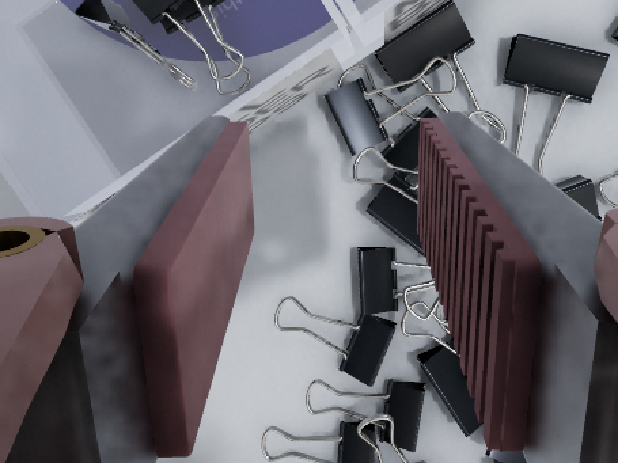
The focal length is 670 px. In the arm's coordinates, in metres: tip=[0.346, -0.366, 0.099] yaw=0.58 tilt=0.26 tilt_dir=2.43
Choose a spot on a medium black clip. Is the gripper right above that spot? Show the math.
Medium black clip: at (435, 29)
Going straight down, the gripper lands at: (355, 164)
Error right in the image ≈ 0.022 m
Error up in the image ≈ 0.036 m
Image right, in the arm's axes = (cos(yaw), sin(yaw)) = (cos(0.58), sin(0.58)) = (0.836, 0.548)
Image up, in the arm's axes = (-sin(yaw), cos(yaw)) = (-0.548, 0.836)
Move = error right * image right + error up * image up = 0.022 * (0.836, 0.548) + 0.036 * (-0.548, 0.836) = (-0.001, 0.042) m
Goal = tip + move = (0.346, -0.366) + (-0.001, 0.042) = (0.345, -0.324) m
Distance to move = sqrt((-0.001)^2 + 0.042^2) = 0.042 m
Lined up (within 0.02 m)? 0.042 >= 0.02, so no
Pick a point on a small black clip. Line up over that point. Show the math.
Small black clip: at (102, 15)
Going straight down, the gripper lands at: (355, 164)
Error right in the image ≈ -0.071 m
Error up in the image ≈ 0.043 m
Image right, in the arm's axes = (cos(yaw), sin(yaw)) = (cos(0.58), sin(0.58)) = (0.836, 0.548)
Image up, in the arm's axes = (-sin(yaw), cos(yaw)) = (-0.548, 0.836)
Move = error right * image right + error up * image up = -0.071 * (0.836, 0.548) + 0.043 * (-0.548, 0.836) = (-0.083, -0.003) m
Goal = tip + move = (0.346, -0.366) + (-0.083, -0.003) = (0.263, -0.369) m
Distance to move = sqrt((-0.083)^2 + (-0.003)^2) = 0.083 m
Lined up before moving (within 0.02 m)? 0.083 >= 0.02, so no
